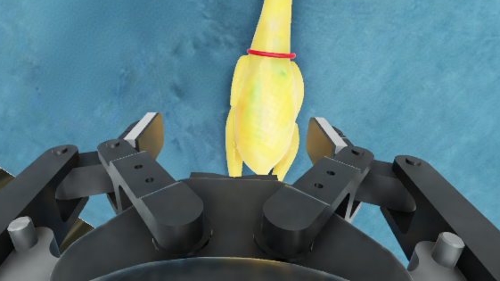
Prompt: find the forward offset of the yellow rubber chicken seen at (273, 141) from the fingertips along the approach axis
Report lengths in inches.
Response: 2.8 inches

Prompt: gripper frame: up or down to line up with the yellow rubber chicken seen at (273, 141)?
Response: Down

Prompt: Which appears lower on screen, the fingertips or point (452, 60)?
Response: The fingertips

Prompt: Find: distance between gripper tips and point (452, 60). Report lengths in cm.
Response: 26.0 centimeters

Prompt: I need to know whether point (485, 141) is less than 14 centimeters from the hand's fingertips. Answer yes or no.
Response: No

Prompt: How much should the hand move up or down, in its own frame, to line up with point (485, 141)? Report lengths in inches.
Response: Down by 2.7 inches

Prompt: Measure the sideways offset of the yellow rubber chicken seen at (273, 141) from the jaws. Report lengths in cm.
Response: Right by 3.5 centimeters

